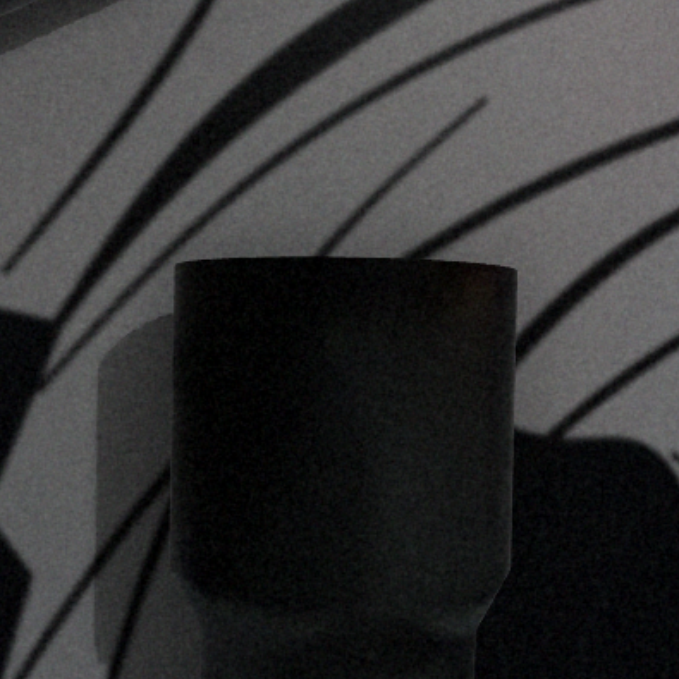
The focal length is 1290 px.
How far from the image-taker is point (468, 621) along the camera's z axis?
6.00 inches

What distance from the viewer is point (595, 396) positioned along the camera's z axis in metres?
0.195

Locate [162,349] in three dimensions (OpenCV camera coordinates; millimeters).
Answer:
(-25, 2, 184)

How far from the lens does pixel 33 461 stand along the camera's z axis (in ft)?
0.593

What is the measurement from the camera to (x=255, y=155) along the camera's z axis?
0.186 metres

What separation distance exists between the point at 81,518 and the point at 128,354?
24 mm

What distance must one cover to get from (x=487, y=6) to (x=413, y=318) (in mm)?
69

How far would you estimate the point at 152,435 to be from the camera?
0.602 feet

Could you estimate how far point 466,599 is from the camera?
14.9 centimetres

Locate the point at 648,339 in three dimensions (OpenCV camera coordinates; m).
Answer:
(0.047, 0.000, 0.196)

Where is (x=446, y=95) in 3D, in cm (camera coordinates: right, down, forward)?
(1.6, -3.6, 19.1)

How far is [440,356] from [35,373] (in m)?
0.065

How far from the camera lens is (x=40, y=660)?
0.181 metres

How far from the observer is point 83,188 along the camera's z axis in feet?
0.598

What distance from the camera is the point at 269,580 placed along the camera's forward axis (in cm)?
14.3
